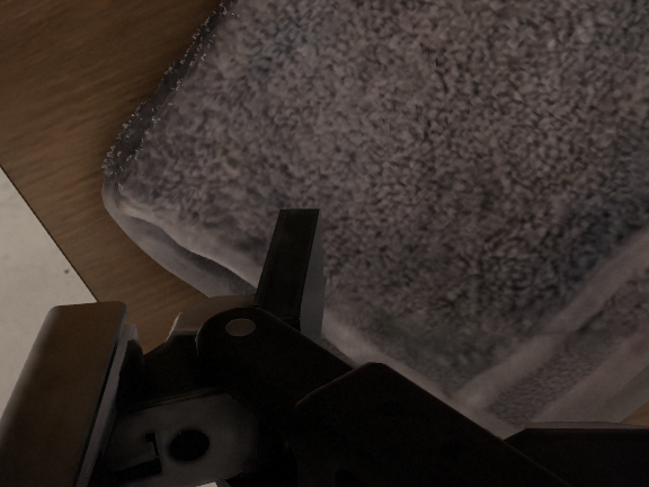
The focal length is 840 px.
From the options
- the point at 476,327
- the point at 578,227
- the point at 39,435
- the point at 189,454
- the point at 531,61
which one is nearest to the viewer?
the point at 39,435

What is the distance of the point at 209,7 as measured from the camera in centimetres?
24.2

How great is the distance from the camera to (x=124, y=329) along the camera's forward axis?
0.11 meters

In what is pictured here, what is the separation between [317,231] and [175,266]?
124mm

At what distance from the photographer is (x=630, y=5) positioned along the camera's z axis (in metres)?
0.21

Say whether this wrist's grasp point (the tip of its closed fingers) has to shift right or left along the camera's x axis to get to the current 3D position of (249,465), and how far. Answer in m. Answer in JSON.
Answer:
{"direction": "left", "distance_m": 0.054}

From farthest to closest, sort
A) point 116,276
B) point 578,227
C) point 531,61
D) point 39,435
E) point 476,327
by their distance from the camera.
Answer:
1. point 116,276
2. point 476,327
3. point 578,227
4. point 531,61
5. point 39,435

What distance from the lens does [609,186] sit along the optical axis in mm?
228

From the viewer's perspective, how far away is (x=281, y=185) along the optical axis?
24.3cm

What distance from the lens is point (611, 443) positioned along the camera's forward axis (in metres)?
0.10

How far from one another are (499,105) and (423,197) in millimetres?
35

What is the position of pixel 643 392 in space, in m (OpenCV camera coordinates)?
(0.110, 0.051, 0.286)

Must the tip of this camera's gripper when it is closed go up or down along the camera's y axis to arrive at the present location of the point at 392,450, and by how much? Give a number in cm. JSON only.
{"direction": "down", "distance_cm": 2.6}

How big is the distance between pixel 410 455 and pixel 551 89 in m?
0.15

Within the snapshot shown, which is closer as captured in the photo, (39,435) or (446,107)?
(39,435)

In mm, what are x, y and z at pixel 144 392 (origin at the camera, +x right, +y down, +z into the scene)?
(-23, 19, 111)

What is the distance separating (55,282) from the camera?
1.16 meters

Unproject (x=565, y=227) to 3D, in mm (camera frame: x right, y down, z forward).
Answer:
(68, -5, 235)

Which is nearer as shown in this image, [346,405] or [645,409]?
[346,405]

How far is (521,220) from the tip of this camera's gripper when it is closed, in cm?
6.9

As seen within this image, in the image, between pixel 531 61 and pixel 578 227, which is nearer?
pixel 531 61

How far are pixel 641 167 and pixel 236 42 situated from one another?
11.4 centimetres

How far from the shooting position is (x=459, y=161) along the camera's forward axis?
23.4cm

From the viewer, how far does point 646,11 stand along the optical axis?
20.8 centimetres

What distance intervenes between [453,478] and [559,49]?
157mm

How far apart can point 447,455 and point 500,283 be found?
0.556 feet

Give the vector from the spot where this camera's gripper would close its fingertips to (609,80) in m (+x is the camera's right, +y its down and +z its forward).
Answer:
(0.030, -0.037, 0.048)
